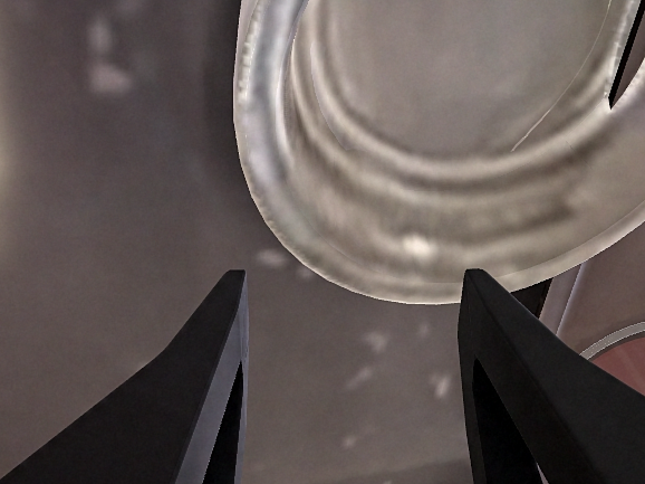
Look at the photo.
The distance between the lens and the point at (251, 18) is 14.4 centimeters.
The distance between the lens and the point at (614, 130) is 20.0 centimeters.
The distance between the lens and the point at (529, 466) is 13.8 centimeters.
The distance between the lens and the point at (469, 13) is 18.6 centimeters.
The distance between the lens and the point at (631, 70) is 19.6 centimeters.
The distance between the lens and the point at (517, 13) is 18.9 centimeters.
